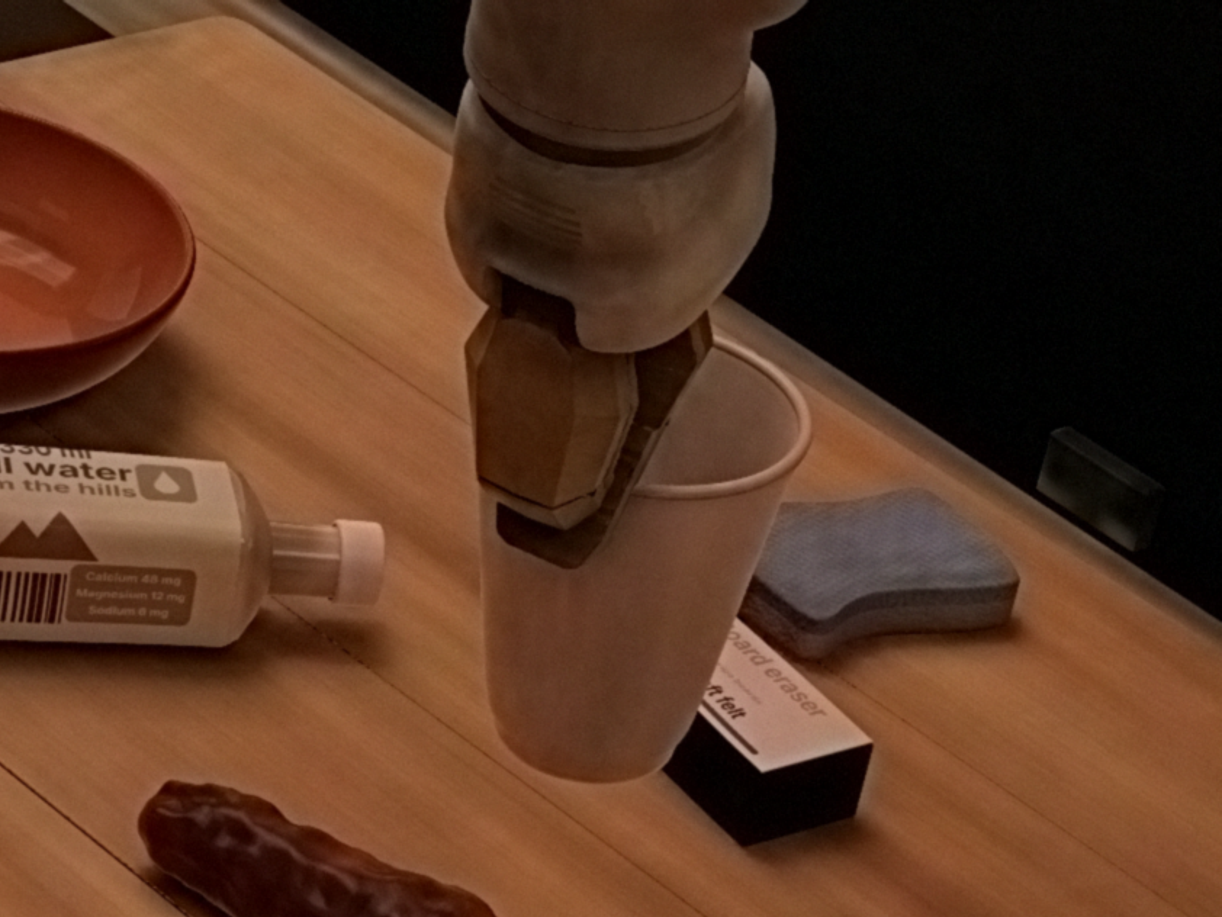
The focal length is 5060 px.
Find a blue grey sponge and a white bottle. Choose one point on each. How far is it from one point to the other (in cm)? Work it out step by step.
Blue grey sponge: at (903, 543), depth ≈ 187.7 cm
White bottle: at (50, 508), depth ≈ 173.4 cm
Difference across the image ≈ 30.4 cm
Depth difference = 187.7 − 173.4 = 14.3 cm
Distance = √(difference across the image² + depth difference²) = √(30.4² + 14.3²) = 33.6 cm
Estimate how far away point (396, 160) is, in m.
2.114
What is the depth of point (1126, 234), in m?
2.060
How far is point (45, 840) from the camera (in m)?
1.659
